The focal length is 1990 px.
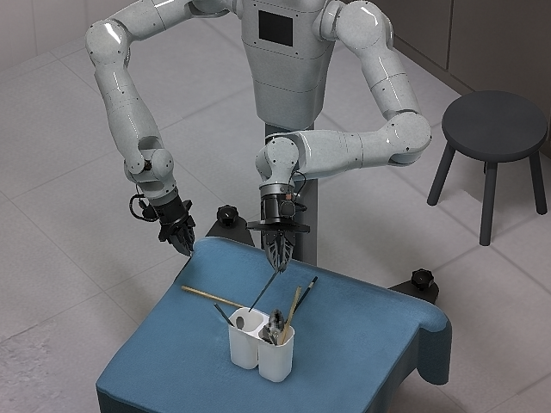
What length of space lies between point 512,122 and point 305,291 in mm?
1124

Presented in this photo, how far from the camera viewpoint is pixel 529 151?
5651 millimetres

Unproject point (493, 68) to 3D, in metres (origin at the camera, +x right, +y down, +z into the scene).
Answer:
(0.675, -0.427, 6.138)

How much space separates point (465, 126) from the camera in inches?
225.17

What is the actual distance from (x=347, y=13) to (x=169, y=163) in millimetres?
547

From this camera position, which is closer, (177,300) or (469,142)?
(177,300)

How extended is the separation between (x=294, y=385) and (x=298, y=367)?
0.060 meters

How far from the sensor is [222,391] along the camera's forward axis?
183.04 inches

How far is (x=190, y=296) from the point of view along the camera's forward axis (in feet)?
16.067

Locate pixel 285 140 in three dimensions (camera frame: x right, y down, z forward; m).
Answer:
(0.022, -0.148, 4.464)

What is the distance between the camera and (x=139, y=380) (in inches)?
184.06

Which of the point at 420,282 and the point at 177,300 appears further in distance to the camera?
the point at 420,282

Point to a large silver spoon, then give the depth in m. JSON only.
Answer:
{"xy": [275, 321], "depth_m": 4.646}

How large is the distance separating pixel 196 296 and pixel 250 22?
698 mm

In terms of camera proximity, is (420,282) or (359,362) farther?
(420,282)

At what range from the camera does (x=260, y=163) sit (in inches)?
176.79

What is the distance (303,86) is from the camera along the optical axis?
15.687 feet

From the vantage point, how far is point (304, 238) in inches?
202.52
